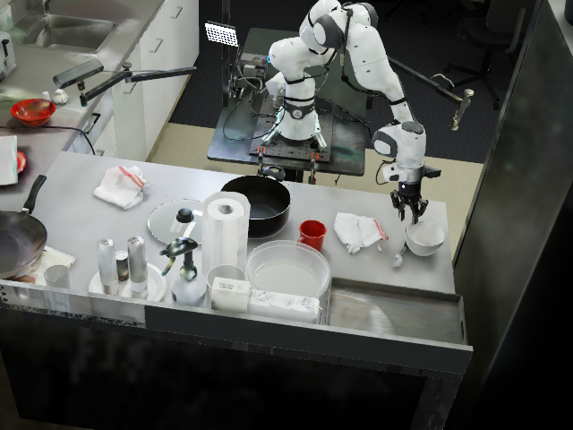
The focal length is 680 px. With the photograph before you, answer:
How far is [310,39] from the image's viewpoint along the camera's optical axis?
230.0 centimetres

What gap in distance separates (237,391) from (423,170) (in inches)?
38.34

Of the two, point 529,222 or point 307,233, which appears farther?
point 307,233

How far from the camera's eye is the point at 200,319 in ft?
6.215

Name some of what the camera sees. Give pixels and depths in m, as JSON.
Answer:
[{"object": "white paper towel roll", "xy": [228, 227], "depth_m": 1.924}, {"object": "frying pan", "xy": [26, 245], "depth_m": 2.167}, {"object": "white bowl", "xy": [421, 237], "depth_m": 2.330}, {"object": "spray bottle", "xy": [186, 279], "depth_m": 1.880}, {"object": "red striped white towel", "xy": [370, 231], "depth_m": 2.318}]

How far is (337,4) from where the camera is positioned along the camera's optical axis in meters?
2.200

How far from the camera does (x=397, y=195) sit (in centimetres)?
226.3

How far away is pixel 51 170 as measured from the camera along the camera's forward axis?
8.164ft

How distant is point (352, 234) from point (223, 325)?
62.2 cm

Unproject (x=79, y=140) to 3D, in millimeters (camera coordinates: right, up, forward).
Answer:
(-863, 311, 2831)

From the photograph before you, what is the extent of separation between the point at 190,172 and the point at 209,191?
13.5cm

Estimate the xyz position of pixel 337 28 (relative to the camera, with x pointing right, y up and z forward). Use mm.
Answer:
(158, 574, 2090)

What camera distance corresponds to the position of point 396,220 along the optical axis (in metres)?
2.421

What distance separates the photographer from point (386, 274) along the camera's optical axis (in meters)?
2.201

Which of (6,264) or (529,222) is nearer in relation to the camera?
(529,222)

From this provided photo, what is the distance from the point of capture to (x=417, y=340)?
6.100 ft

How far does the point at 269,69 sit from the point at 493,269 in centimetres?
157.5

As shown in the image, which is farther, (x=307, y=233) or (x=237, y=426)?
(x=237, y=426)
